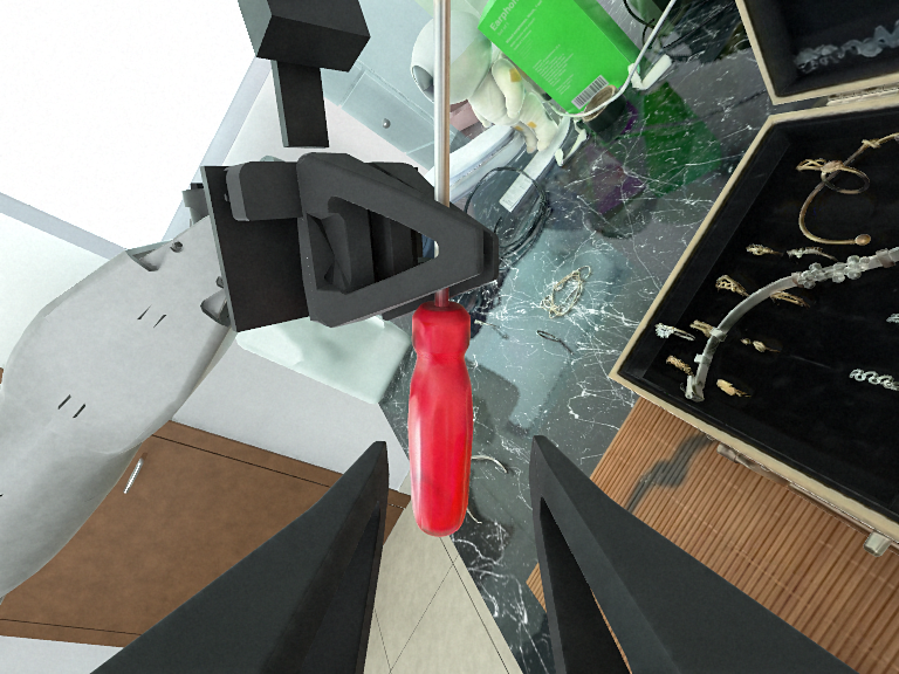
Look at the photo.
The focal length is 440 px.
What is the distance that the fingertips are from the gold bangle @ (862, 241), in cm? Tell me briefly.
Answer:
Estimated at 21.4 cm.
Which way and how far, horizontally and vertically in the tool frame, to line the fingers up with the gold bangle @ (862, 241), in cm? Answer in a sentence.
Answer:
It's 18.1 cm to the right and 2.5 cm up in the gripper's frame.
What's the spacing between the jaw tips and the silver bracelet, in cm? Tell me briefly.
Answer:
Roughly 17.6 cm.
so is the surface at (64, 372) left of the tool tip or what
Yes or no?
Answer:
yes
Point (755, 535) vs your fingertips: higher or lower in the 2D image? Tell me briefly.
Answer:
In the 2D image, point (755, 535) appears lower than the fingertips.
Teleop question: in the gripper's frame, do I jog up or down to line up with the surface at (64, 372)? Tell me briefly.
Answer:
You'd move down.
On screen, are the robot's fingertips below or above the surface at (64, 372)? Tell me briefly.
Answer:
In the 2D image, the robot's fingertips are below the surface at (64, 372).
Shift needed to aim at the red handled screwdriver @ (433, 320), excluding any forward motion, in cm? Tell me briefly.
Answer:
I'd say 0.8 cm to the left and 1.4 cm up.
